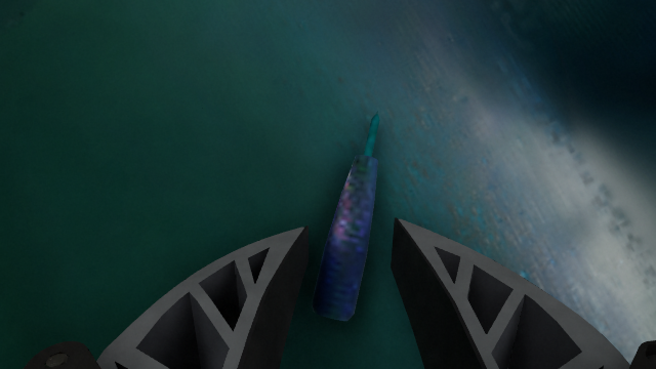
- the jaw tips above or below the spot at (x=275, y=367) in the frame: above
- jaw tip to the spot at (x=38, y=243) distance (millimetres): 93
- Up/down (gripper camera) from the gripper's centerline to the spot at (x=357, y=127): up
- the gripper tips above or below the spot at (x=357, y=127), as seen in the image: below
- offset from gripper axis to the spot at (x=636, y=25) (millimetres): 90 right, 51 up
